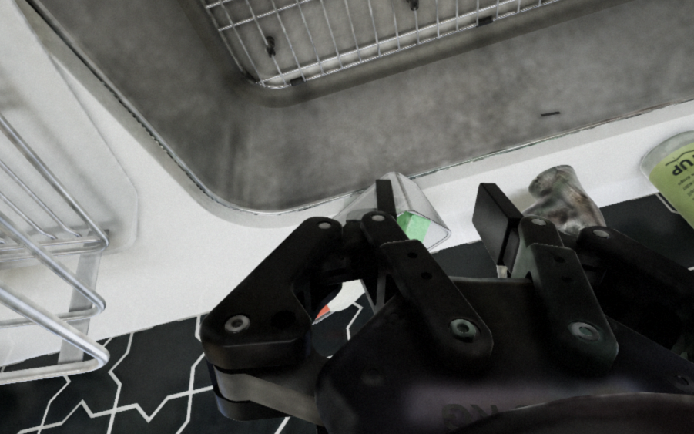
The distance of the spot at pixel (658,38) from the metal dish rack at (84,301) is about 66.3 centimeters.
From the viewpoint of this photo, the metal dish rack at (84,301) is 31.0 centimeters away.
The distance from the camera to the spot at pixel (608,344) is 6.7 centimeters.
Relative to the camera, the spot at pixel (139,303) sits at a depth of 47.1 centimeters.
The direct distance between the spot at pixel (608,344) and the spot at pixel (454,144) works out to 34.9 centimeters.
